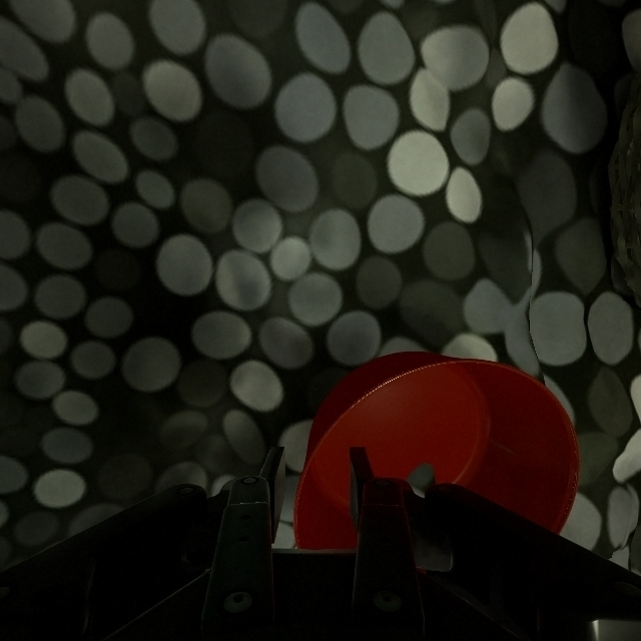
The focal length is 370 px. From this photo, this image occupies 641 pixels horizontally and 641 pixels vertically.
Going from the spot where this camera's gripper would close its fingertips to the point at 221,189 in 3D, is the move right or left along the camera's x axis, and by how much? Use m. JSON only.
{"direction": "left", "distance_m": 0.043}

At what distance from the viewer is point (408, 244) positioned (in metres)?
0.185

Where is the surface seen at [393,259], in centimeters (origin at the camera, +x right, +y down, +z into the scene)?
(3.7, -3.1, 18.6)

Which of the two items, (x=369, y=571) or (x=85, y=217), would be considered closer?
(x=369, y=571)

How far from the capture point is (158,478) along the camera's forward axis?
19.7cm

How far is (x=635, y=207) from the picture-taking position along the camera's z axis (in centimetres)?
18.9

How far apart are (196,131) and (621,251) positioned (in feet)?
0.755

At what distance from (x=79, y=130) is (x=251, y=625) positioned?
0.586ft

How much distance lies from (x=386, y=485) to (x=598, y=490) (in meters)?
0.196

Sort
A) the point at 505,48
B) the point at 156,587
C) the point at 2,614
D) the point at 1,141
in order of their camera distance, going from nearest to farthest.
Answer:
the point at 2,614
the point at 156,587
the point at 1,141
the point at 505,48

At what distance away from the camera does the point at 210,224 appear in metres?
0.172

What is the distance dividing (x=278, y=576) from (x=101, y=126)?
171 millimetres

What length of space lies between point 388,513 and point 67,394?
16.1 cm

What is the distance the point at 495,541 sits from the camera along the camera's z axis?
92 mm

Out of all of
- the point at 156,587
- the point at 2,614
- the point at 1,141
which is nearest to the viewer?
the point at 2,614

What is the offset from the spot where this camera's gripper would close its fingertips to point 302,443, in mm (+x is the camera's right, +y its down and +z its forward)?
(-8, -5, 20)

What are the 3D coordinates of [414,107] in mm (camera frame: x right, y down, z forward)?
(43, -98, 170)

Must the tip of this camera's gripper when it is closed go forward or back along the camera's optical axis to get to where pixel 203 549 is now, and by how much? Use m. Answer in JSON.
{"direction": "back", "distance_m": 0.056}

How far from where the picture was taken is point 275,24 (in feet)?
0.497

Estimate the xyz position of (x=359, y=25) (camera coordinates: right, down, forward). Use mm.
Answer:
(17, -130, 162)

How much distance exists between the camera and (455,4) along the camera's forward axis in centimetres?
16.3

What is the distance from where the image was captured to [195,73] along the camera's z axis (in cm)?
14.9

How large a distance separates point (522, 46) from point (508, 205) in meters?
0.077

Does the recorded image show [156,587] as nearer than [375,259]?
Yes

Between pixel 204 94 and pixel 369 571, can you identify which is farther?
pixel 204 94

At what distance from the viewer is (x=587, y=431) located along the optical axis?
0.216m

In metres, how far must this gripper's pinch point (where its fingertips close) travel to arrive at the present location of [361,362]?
0.055
